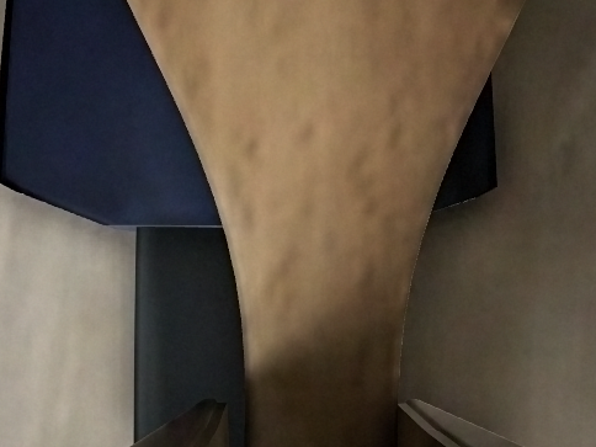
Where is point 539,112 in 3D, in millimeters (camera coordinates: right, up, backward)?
(37, 17, -136)

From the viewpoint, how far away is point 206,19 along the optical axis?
94 mm

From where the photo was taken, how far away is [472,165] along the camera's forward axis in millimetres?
123

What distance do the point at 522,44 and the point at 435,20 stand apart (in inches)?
1.87

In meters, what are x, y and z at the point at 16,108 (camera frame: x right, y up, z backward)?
(-0.038, 0.016, -0.119)

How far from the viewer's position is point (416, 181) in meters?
0.09

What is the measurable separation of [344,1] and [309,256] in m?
0.03

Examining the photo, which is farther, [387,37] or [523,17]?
[523,17]

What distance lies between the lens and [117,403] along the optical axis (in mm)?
128

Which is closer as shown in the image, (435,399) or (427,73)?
(427,73)

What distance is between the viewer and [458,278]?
0.13m

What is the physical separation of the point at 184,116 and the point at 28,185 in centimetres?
3.4

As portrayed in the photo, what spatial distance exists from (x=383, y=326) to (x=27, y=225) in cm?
6.3

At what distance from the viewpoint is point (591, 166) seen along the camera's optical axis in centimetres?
13.5

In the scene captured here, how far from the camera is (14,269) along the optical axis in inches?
5.09

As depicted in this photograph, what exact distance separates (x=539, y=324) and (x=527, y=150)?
0.086ft

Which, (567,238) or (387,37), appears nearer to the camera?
(387,37)

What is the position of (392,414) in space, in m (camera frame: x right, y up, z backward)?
(0.010, -0.020, -0.093)

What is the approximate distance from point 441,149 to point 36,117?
5.7cm

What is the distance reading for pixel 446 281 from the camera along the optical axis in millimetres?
132

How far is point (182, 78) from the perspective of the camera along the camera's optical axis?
0.309 ft
